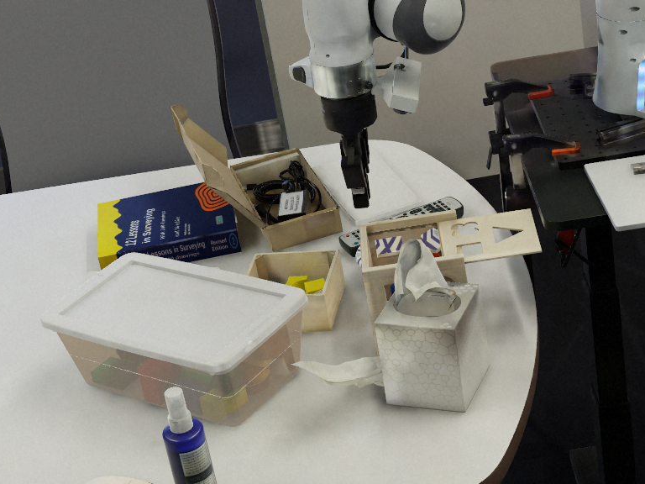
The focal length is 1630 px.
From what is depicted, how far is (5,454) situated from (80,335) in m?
0.188

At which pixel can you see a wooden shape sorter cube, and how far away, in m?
(453,257), 2.197 m

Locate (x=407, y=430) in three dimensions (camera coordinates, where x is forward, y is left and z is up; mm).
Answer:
(2109, -111, -245)

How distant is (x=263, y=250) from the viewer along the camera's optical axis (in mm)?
2601

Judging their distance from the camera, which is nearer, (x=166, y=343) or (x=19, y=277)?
(x=166, y=343)

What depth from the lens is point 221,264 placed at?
8.479 feet

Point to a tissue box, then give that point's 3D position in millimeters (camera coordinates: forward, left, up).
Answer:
[432, 355], at (2092, -142, -145)

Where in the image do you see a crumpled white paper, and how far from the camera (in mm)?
[364,370], 2156 mm

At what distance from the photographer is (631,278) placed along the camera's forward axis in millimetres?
3778

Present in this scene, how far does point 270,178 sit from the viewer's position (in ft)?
9.188

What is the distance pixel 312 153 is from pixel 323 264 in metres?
0.480

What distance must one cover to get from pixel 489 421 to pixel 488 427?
1.3cm

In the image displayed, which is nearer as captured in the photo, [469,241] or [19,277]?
[469,241]

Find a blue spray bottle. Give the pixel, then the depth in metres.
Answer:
[190,446], 1.934 metres

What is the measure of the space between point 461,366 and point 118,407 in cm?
50.0

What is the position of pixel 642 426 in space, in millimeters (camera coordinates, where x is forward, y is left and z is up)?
(3277, -646, -373)

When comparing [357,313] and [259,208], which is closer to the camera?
[357,313]

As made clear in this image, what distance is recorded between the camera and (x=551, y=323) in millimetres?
3665

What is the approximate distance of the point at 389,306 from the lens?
2.132m

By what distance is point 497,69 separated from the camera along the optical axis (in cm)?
272.6

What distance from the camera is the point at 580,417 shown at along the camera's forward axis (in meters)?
3.339
